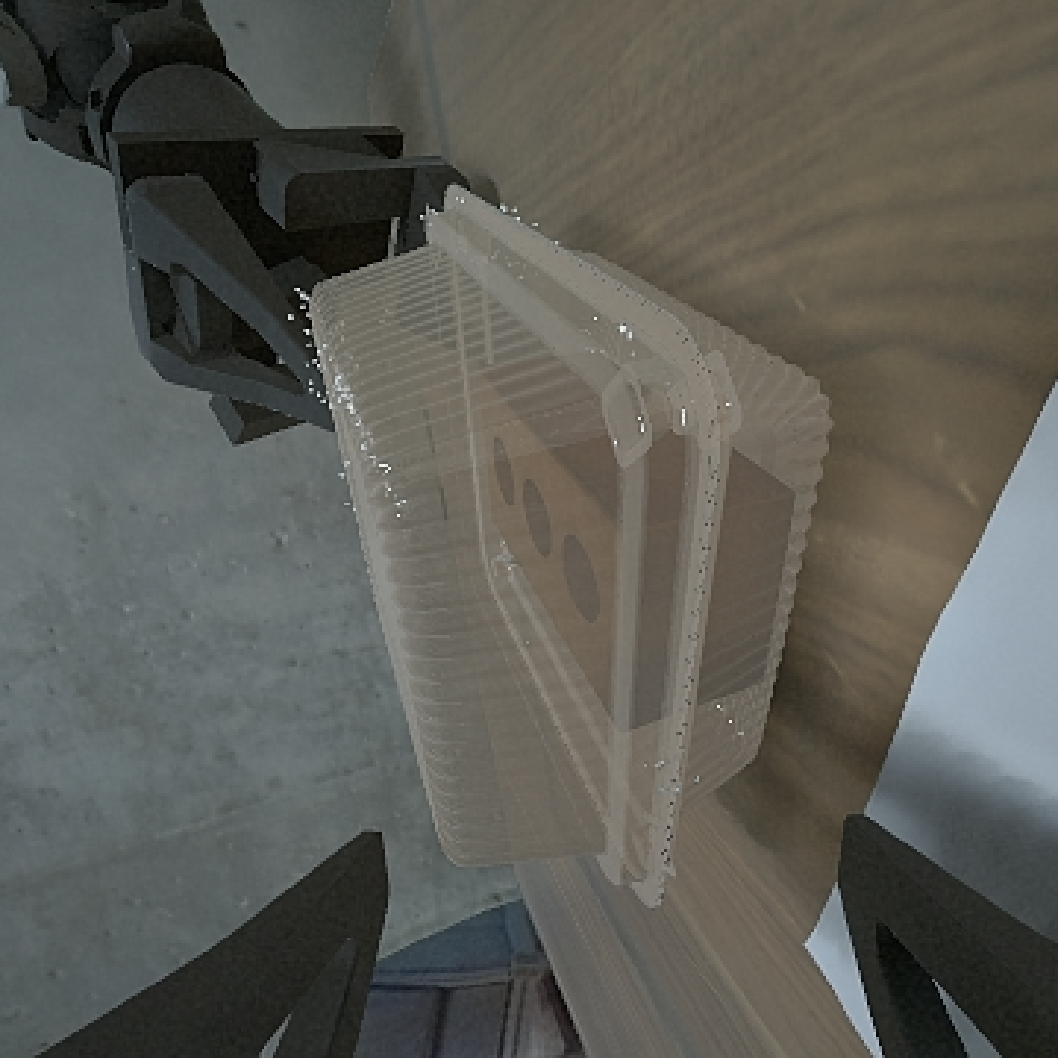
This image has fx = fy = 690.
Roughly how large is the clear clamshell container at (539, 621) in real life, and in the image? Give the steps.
True span ≈ 12.4 cm
Edge pixels: (453, 863), (592, 252)
Span in the image = √((592 - 453)² + (863 - 252)²) = 627 px
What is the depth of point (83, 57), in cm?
26.2
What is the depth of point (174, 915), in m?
0.608
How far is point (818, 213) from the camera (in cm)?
11.8
